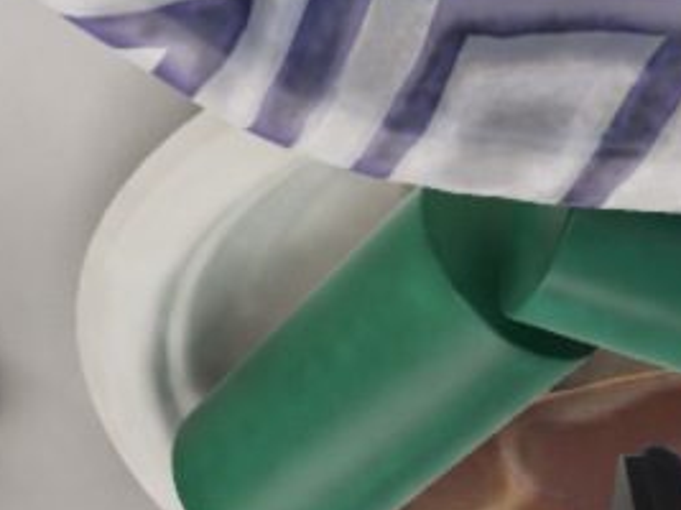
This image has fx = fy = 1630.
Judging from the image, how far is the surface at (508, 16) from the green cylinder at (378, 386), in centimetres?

roughly 5.6cm

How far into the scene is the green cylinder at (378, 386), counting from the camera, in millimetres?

Its depth is about 198mm.

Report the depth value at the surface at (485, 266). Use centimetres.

Its depth is about 19.4cm.

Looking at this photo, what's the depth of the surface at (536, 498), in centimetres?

Roughly 23.6cm.

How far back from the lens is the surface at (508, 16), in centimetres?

Around 16.0cm.

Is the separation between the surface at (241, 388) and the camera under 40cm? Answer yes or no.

Yes

